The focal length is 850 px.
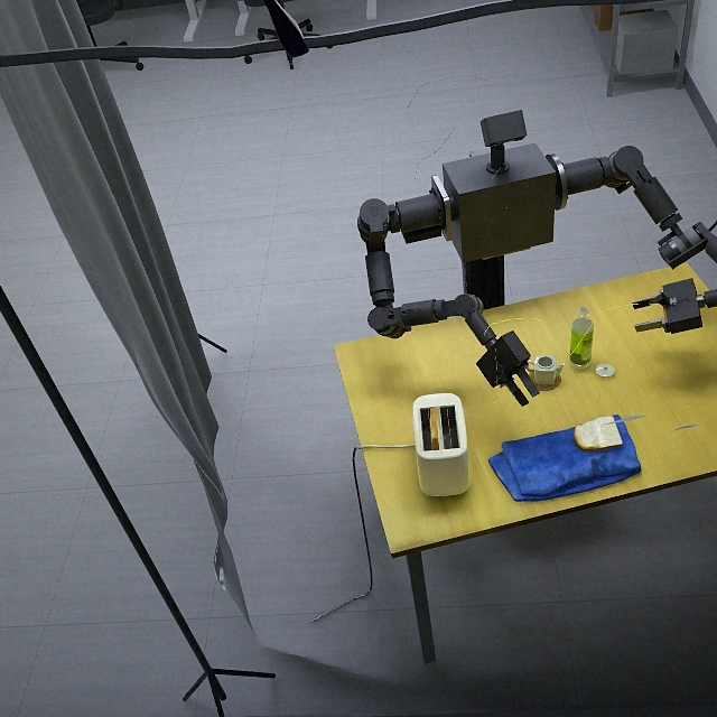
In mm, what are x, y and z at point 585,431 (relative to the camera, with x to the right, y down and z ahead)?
(616, 199, 2302)

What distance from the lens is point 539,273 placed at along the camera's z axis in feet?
13.152

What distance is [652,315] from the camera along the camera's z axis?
8.707 ft

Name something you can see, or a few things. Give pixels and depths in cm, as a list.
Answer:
- bread slice (608, 435): 228.1 cm
- water bottle (578, 357): 250.0 cm
- blue folded towel (540, 456): 228.7 cm
- white toaster (440, 478): 220.7 cm

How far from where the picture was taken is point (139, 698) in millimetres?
2766

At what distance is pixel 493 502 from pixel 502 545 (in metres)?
0.825

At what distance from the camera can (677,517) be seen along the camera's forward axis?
9.795 feet

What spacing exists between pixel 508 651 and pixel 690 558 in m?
0.711

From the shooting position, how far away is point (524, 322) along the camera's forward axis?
2.707 meters

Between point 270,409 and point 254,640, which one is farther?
point 270,409

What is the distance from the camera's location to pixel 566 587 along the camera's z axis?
2.849 metres

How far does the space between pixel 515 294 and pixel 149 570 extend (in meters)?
2.373

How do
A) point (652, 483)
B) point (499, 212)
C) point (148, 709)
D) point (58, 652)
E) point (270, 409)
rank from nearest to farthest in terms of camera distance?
point (652, 483)
point (499, 212)
point (148, 709)
point (58, 652)
point (270, 409)

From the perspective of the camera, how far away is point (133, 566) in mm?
3134

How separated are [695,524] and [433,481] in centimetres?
125.3

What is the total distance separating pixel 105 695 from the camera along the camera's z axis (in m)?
2.790

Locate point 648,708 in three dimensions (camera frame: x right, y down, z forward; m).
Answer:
(0.839, 1.014, 2.456)

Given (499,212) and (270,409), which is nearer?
(499,212)
